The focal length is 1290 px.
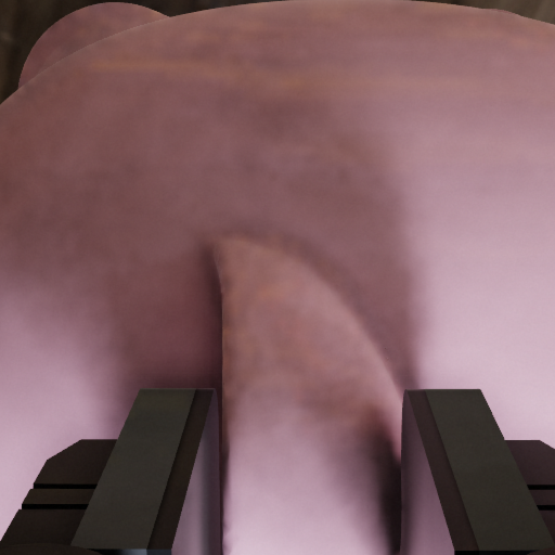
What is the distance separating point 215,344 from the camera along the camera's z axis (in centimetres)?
13.3

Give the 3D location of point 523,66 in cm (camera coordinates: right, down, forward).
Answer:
(3.0, -2.6, 15.9)

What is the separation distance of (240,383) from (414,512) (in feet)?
0.060

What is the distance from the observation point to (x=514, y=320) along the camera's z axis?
136mm

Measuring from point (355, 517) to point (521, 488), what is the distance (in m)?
0.023

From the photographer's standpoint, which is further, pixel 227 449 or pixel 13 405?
pixel 13 405

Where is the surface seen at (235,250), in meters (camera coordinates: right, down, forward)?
(-0.004, -0.003, 0.130)

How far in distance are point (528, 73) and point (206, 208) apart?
47 mm

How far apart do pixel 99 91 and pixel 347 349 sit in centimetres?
5.2

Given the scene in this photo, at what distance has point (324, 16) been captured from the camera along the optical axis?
0.542 ft

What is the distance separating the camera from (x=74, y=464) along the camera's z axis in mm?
109

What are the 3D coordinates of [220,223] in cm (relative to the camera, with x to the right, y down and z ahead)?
(-0.6, -0.6, 13.8)

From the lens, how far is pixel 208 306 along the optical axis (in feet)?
0.440

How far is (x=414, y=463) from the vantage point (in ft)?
0.355

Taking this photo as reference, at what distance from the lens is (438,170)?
144 millimetres

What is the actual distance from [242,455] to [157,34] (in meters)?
0.075

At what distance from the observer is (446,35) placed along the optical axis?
0.534 ft

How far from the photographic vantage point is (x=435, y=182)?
143 millimetres
